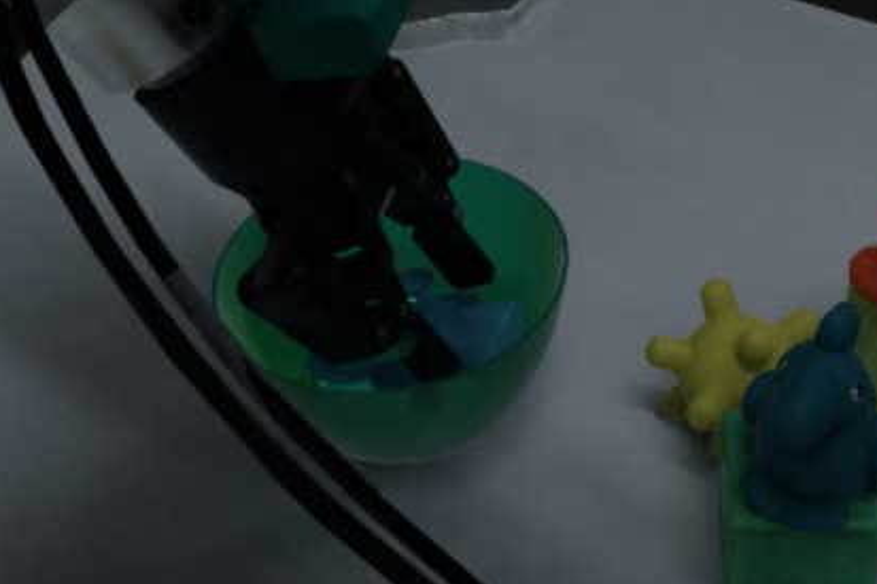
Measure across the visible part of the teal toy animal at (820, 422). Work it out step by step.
Actual size ≈ 5.4 cm
Opposite edges: (772, 369), (872, 479)
Size in pixels = √((872 - 772)² + (479 - 369)²) = 149 px
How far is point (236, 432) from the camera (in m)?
0.226
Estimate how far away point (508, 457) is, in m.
0.535
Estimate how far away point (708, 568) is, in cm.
48.2
